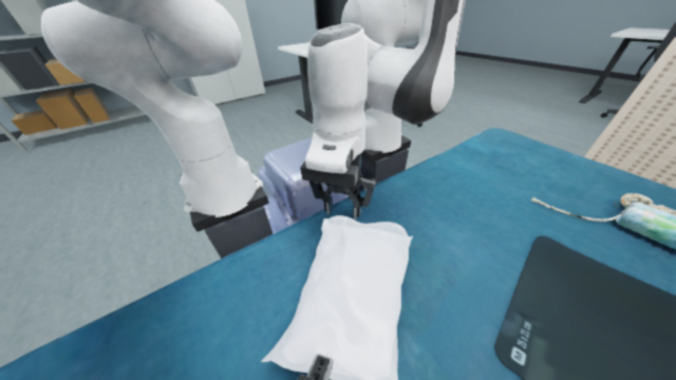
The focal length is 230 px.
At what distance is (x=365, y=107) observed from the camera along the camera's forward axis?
0.390m

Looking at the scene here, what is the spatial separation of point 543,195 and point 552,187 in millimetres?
56

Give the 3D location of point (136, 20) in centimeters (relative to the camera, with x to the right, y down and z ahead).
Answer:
(-23.8, -20.1, 27.4)

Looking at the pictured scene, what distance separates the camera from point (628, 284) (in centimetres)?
40.0

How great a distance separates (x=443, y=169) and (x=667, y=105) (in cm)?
82.3

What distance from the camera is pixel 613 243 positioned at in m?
0.468

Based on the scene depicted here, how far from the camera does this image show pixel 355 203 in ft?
1.564

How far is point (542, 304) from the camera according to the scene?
37.9cm

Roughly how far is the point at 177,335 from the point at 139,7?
44.7 cm

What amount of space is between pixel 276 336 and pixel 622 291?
580 millimetres

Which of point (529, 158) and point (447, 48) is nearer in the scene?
point (447, 48)

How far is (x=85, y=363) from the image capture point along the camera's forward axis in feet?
1.104

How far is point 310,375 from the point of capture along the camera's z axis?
0.233 m

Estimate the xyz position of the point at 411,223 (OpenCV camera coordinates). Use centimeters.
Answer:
(16.7, 7.6, 52.5)

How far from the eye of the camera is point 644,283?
1.315 feet

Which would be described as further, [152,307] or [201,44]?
[152,307]

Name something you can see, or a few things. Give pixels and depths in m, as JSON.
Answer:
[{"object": "light blue drink can", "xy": [642, 224], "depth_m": 0.461}, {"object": "translucent white bag", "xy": [365, 287], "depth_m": 0.355}]

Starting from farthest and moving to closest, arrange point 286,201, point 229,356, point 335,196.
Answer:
point 335,196, point 286,201, point 229,356
